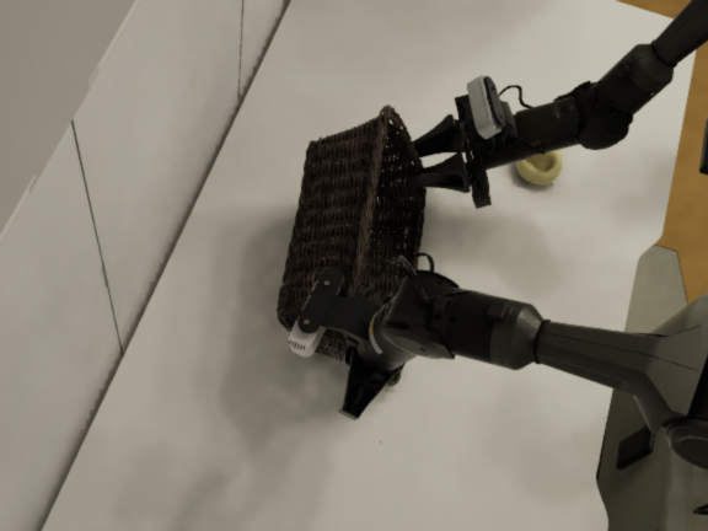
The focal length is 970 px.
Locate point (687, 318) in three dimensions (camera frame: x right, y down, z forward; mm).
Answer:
(498, 80, 1477)

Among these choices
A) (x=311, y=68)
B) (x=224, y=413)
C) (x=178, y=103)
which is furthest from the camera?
(x=311, y=68)

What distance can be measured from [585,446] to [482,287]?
0.232 m

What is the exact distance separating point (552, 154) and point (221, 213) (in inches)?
17.53

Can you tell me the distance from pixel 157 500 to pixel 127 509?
0.034m

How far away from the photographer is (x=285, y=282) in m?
1.070

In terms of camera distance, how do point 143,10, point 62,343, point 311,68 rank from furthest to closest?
point 311,68 → point 62,343 → point 143,10

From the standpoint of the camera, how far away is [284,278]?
3.550 feet

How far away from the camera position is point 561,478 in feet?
3.747

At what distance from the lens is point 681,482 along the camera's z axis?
1.350 meters

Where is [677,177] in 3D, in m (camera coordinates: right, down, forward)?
(0.755, -0.205, 2.305)

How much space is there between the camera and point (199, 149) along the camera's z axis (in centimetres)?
121.6

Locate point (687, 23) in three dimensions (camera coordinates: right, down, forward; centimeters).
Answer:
(35.4, -25.6, 104.9)

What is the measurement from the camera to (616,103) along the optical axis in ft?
3.671

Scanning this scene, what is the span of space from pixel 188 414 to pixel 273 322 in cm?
15.4

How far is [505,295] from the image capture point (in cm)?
124.6

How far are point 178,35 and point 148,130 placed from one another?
0.099 metres

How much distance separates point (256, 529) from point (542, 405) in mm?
374

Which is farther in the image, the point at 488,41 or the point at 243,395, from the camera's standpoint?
the point at 488,41

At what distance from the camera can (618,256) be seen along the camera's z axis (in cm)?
129.5

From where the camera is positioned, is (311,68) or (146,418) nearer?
(146,418)

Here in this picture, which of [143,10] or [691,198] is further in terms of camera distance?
[691,198]

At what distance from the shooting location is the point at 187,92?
1.065 meters
